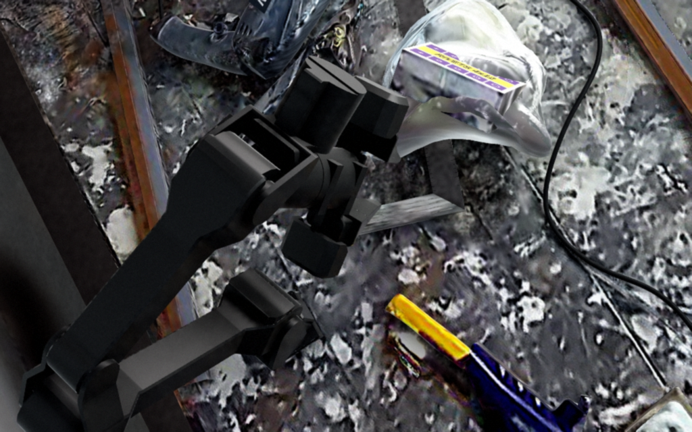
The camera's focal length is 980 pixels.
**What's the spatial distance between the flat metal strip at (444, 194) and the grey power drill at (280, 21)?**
The real-world distance between the flat metal strip at (444, 194) and the grey power drill at (280, 21) is approximately 10.8 inches.

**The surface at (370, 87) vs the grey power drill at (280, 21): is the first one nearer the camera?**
Yes

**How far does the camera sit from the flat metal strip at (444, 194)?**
The image puts the flat metal strip at (444, 194) at a depth of 43.5 inches.

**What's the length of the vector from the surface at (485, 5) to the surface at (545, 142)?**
distance from the surface at (485, 5) to the surface at (545, 142) is roughly 7.0 inches

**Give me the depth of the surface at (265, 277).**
The camera depth at the surface at (265, 277) is 40.2 inches.

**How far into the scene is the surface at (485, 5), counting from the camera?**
In camera coordinates, the surface at (485, 5) has a depth of 42.3 inches.

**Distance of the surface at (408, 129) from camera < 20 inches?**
No

